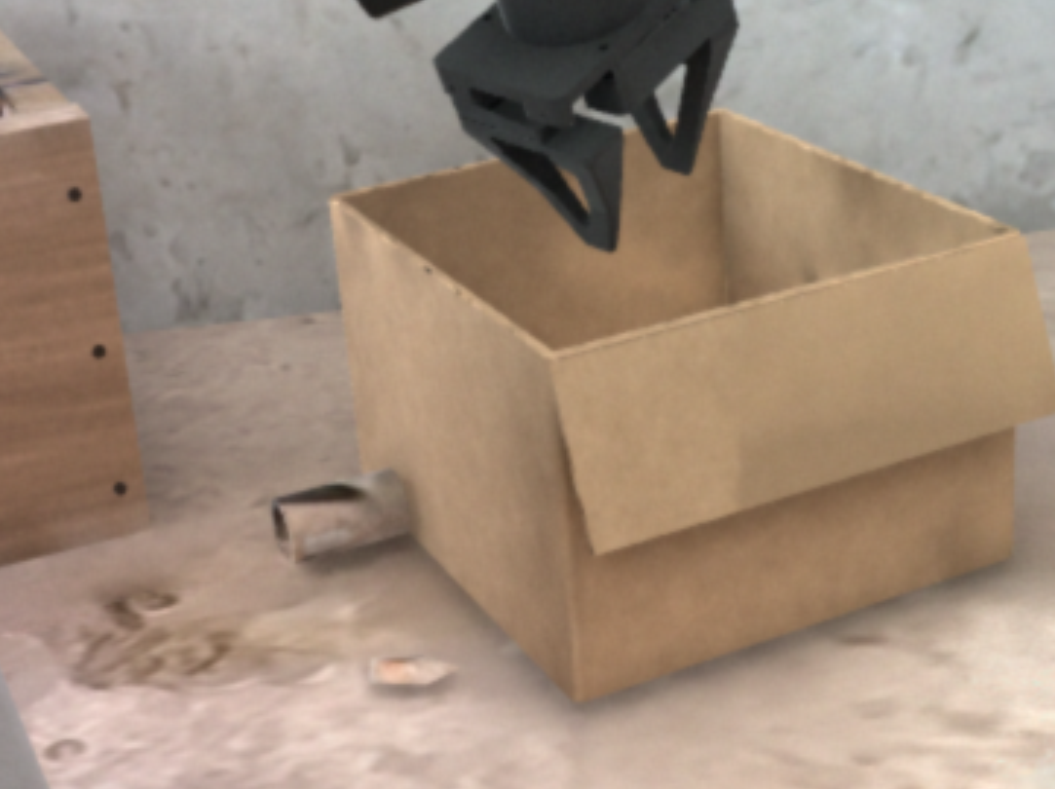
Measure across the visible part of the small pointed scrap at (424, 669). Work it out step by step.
Real span ≈ 3.3 cm
Opposite edges: (371, 669), (458, 669)
Span in pixels = 458 - 371 = 87 px
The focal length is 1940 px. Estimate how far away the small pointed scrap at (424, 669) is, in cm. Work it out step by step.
Distance = focal length * real span / span in pixels = 1940 * 3.3 / 87 = 73.6 cm
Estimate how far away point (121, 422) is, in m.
0.835
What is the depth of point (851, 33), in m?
1.047
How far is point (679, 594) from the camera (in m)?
0.706
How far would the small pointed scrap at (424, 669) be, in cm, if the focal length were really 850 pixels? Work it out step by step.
Distance = focal length * real span / span in pixels = 850 * 3.3 / 87 = 32.2 cm
